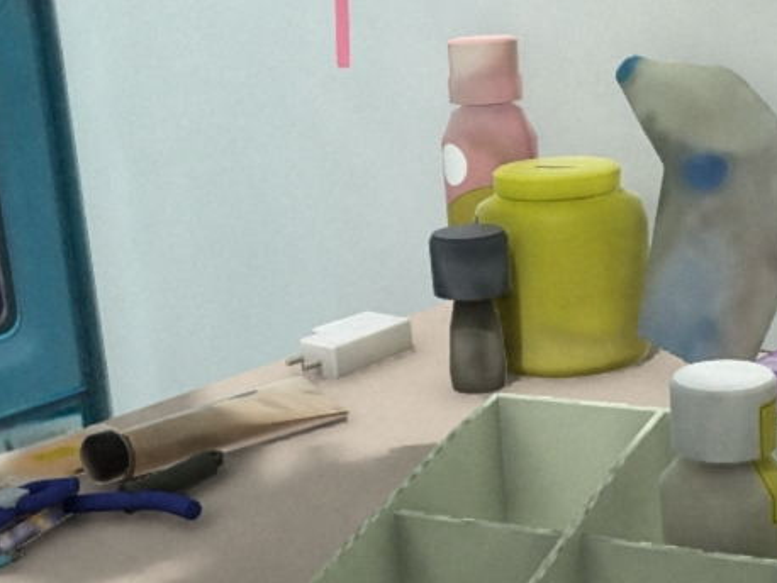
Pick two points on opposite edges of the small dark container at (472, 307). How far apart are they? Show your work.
True span ≈ 9.2 cm
Endpoints: (467, 223), (478, 394)
Span in the image = √((478 − 467)² + (394 − 223)²) = 171 px
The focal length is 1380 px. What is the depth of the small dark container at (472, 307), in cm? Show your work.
Depth = focal length × true span ÷ span in the image = 1380 × 9.2 ÷ 171 = 74.2 cm
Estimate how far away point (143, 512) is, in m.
0.610
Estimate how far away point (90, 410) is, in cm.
121.7
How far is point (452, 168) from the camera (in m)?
0.842
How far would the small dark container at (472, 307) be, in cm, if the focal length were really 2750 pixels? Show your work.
Depth = focal length × true span ÷ span in the image = 2750 × 9.2 ÷ 171 = 148.0 cm
